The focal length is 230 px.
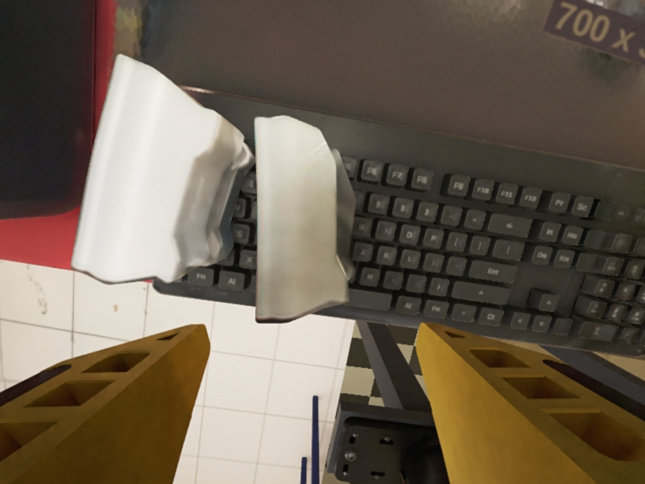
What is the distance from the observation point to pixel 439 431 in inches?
2.91

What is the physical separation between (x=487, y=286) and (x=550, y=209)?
0.247 feet

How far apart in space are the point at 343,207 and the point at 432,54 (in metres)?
0.154

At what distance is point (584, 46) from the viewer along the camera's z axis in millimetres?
189

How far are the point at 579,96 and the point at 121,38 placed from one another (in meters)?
0.371

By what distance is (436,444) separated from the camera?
0.232 meters

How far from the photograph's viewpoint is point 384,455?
241mm

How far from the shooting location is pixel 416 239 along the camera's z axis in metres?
0.184

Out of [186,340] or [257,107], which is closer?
[186,340]

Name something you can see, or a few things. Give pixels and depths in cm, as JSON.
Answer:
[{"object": "chair", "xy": [314, 430], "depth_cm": 95.6}]

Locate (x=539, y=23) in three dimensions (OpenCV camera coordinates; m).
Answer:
(0.172, -0.173, 0.186)

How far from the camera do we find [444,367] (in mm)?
71

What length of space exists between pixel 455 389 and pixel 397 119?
19.5 cm

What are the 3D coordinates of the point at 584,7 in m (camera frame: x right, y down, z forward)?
(0.206, -0.185, 0.185)

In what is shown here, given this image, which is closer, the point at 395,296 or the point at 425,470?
the point at 395,296

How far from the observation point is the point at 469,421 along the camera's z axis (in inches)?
2.30

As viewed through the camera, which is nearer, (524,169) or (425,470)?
(524,169)

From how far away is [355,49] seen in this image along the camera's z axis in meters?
0.185
